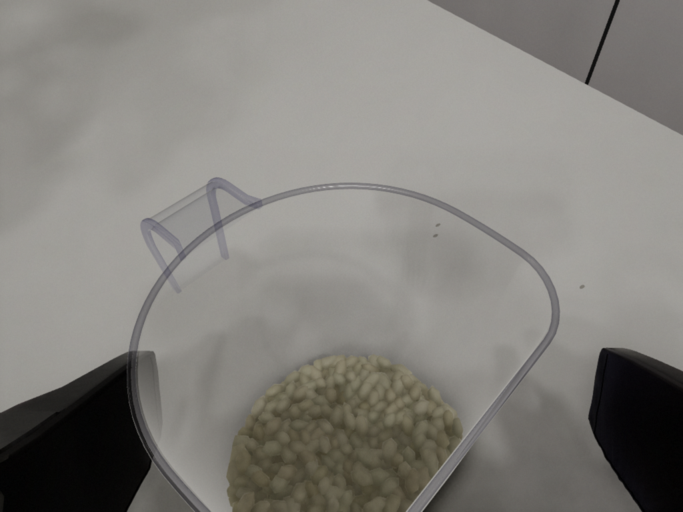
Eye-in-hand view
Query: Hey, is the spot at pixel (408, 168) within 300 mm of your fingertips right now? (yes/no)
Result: Yes
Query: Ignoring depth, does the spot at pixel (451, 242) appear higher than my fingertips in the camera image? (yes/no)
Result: Yes.
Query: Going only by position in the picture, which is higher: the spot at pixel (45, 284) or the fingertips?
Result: The spot at pixel (45, 284) is higher in the picture.
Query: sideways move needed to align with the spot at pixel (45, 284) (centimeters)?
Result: For the fingers to line up with the spot at pixel (45, 284), the hand should shift 11.8 cm to the left.
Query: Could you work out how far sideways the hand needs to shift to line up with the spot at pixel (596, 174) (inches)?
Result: The lateral shift required before the jaws line up with the spot at pixel (596, 174) is 4.2 in to the right.
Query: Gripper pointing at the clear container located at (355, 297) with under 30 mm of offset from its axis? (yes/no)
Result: Yes
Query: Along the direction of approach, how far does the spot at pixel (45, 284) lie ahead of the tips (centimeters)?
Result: For the fingertips to be even with the spot at pixel (45, 284), the arm must advance 7.2 cm.
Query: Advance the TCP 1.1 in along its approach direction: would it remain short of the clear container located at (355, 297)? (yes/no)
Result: No
